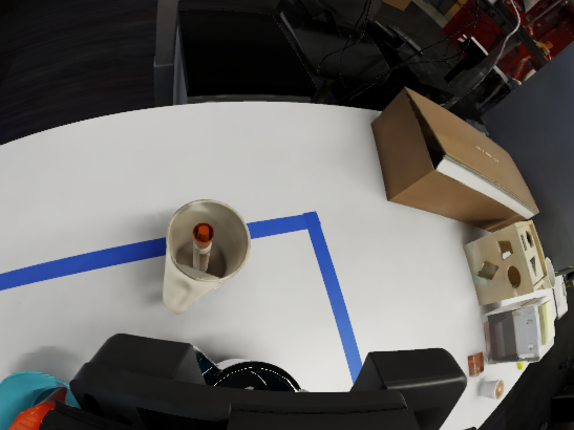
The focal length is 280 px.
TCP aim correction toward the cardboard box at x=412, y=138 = Right: 22.1 cm; up: 17.0 cm.
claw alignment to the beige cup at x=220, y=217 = Left: 6.4 cm; up: 6.5 cm.
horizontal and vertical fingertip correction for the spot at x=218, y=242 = Left: 7.9 cm; up: 2.3 cm.
